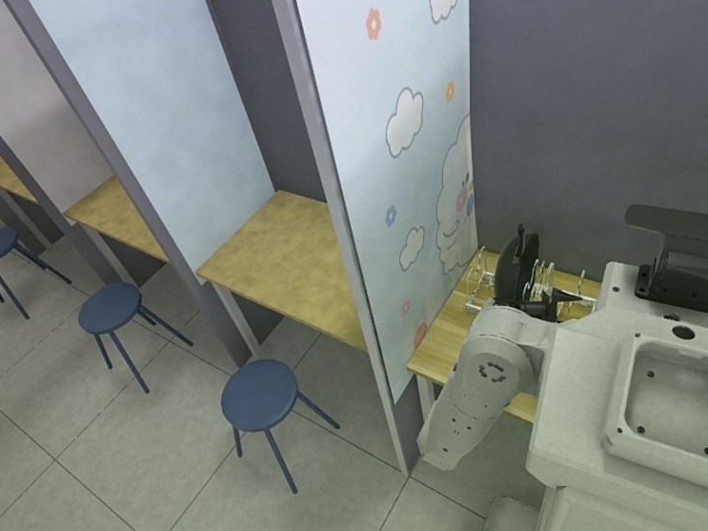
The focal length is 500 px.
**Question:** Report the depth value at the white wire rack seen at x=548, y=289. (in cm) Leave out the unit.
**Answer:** 174

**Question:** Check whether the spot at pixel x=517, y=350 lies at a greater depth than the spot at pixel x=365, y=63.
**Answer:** Nope

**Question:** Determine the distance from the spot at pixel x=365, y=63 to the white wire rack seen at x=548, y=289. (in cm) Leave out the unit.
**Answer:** 111

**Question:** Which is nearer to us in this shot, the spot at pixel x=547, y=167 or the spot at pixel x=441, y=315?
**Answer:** spot at pixel x=547, y=167

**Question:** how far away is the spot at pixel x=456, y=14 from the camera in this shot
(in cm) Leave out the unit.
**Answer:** 125

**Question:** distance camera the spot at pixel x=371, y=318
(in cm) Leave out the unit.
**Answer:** 137

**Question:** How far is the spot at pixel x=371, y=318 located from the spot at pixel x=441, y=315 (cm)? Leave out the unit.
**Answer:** 51

